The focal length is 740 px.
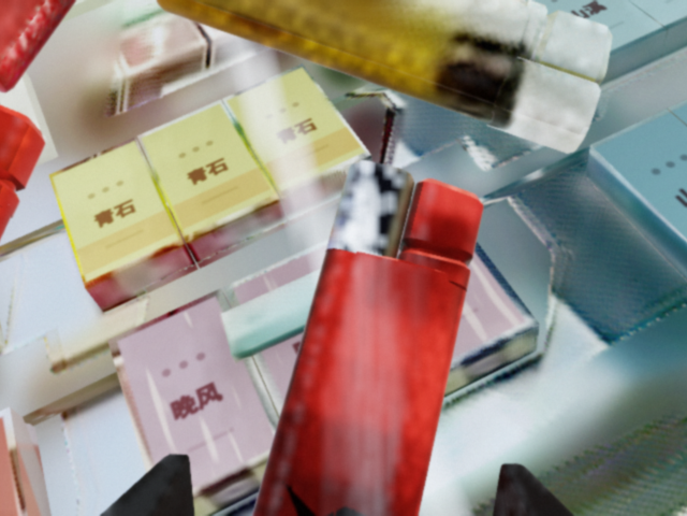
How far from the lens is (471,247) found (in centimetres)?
11.7

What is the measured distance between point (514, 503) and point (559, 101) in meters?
0.066

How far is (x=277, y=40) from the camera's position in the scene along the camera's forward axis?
13.1cm

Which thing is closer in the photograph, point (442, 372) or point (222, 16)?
point (442, 372)

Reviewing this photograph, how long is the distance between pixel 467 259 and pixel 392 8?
0.046 m

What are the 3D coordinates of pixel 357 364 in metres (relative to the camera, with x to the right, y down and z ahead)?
(0.002, 0.016, 0.110)

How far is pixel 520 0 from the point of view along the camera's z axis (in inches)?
5.14

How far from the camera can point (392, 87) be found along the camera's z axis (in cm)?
13.1

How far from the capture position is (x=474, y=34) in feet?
0.417

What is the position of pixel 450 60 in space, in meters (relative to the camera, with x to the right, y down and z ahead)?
(0.018, -0.033, 0.126)

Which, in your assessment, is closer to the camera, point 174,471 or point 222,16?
point 174,471

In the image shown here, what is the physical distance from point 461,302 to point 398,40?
1.83 inches

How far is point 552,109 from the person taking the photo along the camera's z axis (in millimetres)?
123

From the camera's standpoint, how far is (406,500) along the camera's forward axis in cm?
10.4

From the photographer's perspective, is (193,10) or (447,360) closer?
(447,360)

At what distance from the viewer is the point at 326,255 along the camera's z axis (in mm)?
117
